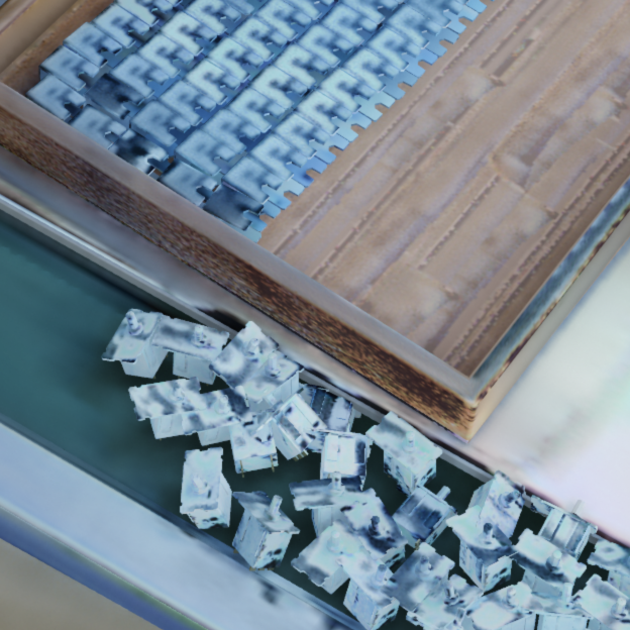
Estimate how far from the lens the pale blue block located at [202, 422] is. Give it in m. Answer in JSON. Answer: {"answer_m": 1.98}
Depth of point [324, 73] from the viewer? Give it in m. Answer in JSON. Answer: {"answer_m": 2.10}
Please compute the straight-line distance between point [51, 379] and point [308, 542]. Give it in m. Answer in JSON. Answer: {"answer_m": 0.19}
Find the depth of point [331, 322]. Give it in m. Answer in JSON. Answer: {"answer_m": 1.99}
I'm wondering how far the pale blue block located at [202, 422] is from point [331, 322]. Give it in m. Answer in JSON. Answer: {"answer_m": 0.10}
